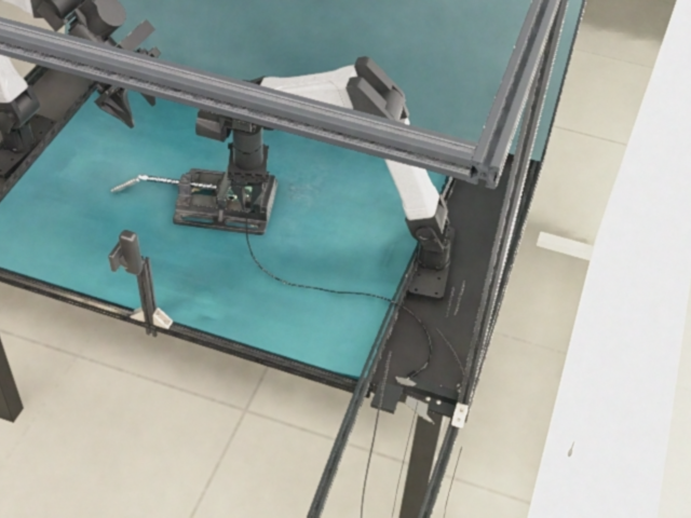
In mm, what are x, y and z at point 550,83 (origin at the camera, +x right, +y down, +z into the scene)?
(432, -371, 2065)

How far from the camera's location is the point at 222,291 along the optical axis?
74.96 inches

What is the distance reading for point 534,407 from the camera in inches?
104.19

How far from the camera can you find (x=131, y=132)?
221.1 centimetres

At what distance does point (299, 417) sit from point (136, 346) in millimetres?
505

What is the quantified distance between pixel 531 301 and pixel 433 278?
1.040 metres

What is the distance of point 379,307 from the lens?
1.890 m

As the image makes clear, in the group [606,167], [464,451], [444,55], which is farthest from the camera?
[606,167]

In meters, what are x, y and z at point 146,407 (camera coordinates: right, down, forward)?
(-0.523, 0.390, 2.586)

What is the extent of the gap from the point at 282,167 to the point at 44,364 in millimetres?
972

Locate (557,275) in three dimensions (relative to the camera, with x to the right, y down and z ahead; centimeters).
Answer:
(64.7, 5.1, 298.2)

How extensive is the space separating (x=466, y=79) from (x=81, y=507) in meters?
1.364

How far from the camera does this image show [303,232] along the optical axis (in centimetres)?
202.4

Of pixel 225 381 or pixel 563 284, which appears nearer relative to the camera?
pixel 225 381

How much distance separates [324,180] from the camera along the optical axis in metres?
2.135

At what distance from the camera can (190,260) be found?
6.415 feet

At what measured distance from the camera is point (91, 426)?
2.537 meters

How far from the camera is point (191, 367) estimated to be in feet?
8.794

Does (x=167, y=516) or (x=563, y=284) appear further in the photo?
(x=563, y=284)

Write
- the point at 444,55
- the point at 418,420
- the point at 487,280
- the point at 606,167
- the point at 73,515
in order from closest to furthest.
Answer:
the point at 487,280
the point at 418,420
the point at 444,55
the point at 73,515
the point at 606,167

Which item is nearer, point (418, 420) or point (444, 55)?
point (418, 420)

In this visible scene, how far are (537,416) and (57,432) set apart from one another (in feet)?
4.117

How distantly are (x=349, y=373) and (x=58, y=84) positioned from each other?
1.067m
